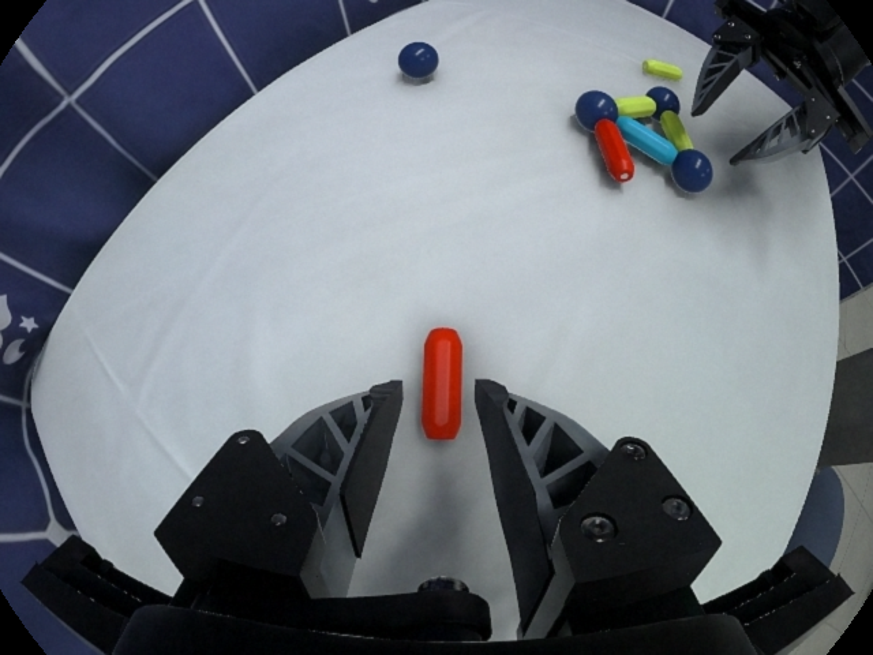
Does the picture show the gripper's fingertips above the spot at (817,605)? Yes.
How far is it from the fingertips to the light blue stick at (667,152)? 9.4 inches away.
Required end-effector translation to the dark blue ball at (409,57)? The move is 1.1 inches left, 8.0 inches up and 6.6 inches forward.
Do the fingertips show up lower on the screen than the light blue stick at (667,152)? Yes.
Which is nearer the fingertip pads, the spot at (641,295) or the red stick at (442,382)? Looks like the red stick at (442,382).
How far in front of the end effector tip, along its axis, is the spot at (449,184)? Approx. 4.7 inches.
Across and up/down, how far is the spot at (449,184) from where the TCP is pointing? Move 0.2 inches right and 3.4 inches up to align with the spot at (449,184).
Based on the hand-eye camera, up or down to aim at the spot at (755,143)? Direction: up.
